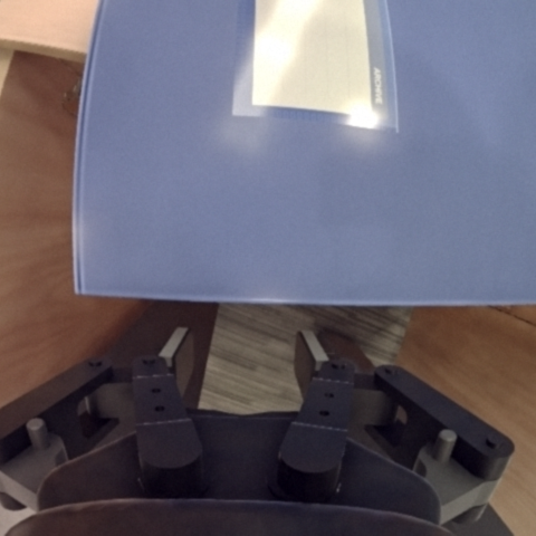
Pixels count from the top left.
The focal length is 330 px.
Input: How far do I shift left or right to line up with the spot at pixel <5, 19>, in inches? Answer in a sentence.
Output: Measured sideways from the fingers, the position of the spot at pixel <5, 19> is 6.1 in left.
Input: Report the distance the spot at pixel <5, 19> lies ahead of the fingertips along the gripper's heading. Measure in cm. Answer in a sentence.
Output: Along the gripper's pointing direction, the spot at pixel <5, 19> lies ahead of the fingertips by 0.7 cm.
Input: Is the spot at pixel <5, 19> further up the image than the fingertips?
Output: Yes.
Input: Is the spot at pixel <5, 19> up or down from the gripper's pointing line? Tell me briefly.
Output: Shift up.
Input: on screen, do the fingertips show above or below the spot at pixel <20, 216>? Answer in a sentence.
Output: The fingertips appear below the spot at pixel <20, 216> in the shot.
